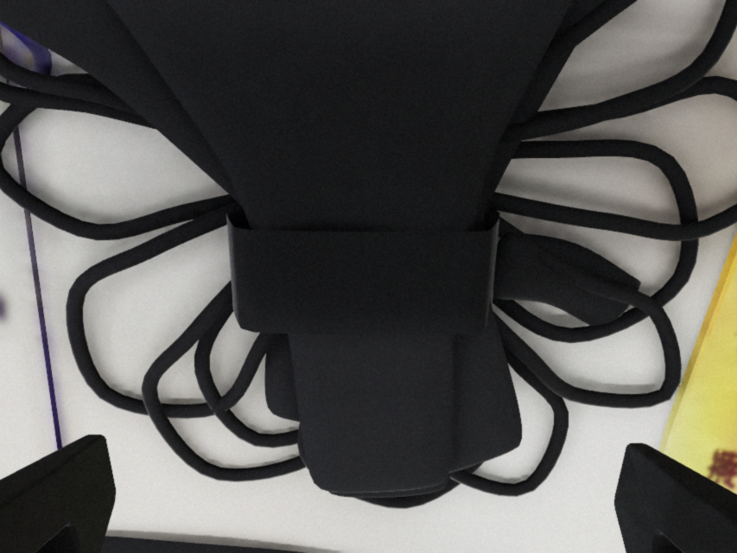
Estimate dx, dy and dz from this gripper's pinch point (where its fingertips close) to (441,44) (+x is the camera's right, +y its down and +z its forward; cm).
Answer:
(1.8, -8.9, 4.4)

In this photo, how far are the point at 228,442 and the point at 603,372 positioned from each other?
138 mm

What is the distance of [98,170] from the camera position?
204 mm

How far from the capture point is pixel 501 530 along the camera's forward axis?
0.835 ft

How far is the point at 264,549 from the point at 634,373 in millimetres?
155

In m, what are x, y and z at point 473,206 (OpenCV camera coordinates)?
(0.028, -0.018, 0.171)

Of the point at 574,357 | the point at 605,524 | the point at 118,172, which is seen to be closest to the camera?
the point at 118,172

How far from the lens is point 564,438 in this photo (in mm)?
233

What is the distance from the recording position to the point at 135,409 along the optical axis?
0.228 m

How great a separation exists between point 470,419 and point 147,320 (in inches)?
4.46

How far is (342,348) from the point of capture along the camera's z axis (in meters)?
0.185

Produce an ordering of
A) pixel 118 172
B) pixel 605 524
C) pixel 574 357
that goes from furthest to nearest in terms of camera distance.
pixel 605 524
pixel 574 357
pixel 118 172

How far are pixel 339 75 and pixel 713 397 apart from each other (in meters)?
0.172

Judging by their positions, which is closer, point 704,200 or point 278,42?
point 278,42

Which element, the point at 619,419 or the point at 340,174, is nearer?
the point at 340,174

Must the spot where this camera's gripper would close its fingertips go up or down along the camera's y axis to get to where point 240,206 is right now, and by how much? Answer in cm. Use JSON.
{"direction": "up", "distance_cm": 5.3}

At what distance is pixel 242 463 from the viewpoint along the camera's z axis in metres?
0.243

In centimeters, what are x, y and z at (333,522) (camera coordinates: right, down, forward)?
(-1.4, 9.6, 25.3)

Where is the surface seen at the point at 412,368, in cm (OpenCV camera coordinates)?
(1.3, 2.7, 18.7)

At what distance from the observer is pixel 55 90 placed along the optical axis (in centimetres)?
18.4

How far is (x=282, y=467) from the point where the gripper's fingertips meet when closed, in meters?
0.135

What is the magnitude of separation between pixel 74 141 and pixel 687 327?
21.1 centimetres

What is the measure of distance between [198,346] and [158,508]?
7.8 cm

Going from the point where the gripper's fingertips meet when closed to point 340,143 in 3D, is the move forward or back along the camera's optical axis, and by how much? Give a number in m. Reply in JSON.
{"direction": "forward", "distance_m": 0.051}

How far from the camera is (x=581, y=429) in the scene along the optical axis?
0.781 feet

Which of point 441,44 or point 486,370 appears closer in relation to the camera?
point 441,44

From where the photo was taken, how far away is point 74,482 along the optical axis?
0.323 feet
